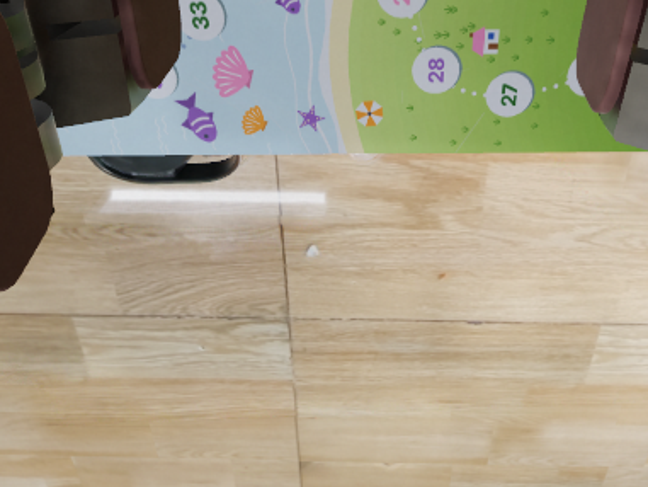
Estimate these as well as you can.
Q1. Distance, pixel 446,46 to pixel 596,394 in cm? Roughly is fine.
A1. approx 65 cm

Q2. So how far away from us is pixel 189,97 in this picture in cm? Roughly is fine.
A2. Maybe 27 cm.

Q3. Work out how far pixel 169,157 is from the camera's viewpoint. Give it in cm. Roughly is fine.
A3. It's about 44 cm away.

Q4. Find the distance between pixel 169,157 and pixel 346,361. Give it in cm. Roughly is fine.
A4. That's roughly 41 cm.

